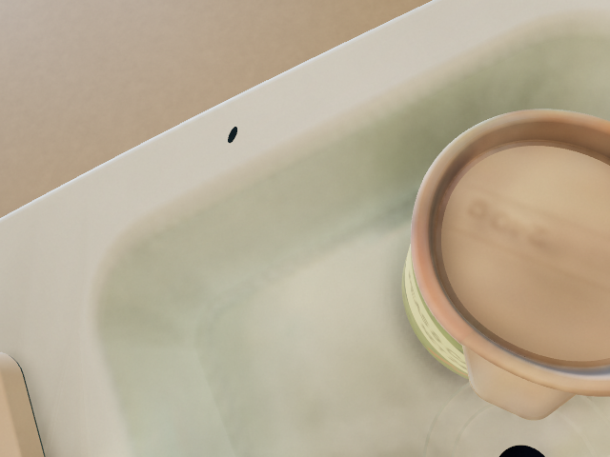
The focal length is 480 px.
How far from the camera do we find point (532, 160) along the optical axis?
0.388ft

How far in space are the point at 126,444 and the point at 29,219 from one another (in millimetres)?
64

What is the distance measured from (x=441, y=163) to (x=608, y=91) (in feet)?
0.229

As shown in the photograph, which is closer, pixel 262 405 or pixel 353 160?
pixel 353 160

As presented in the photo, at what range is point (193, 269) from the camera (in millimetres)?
149

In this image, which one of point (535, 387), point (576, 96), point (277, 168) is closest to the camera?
point (535, 387)

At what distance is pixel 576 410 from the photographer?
150 mm

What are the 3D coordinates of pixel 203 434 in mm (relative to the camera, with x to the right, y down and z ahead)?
(-30, 60, 140)

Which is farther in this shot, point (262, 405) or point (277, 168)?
point (262, 405)

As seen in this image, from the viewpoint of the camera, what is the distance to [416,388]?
0.157 m

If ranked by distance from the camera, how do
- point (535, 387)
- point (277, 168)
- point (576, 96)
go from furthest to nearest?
point (576, 96) → point (277, 168) → point (535, 387)

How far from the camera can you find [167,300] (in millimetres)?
148

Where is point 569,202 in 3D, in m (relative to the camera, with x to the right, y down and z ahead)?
(0.063, -0.006, 0.114)

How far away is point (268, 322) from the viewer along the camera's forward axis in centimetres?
17.0

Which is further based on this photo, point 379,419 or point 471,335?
point 379,419

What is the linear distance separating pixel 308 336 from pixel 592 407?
9.2cm

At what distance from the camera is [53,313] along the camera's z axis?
0.118m

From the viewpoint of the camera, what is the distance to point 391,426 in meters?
0.154

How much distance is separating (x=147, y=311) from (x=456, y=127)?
0.355ft

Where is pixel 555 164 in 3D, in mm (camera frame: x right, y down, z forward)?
(61, -16, 117)

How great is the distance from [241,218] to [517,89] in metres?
0.092

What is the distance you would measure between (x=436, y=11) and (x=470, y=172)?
48mm

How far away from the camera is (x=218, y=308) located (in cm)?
17.3
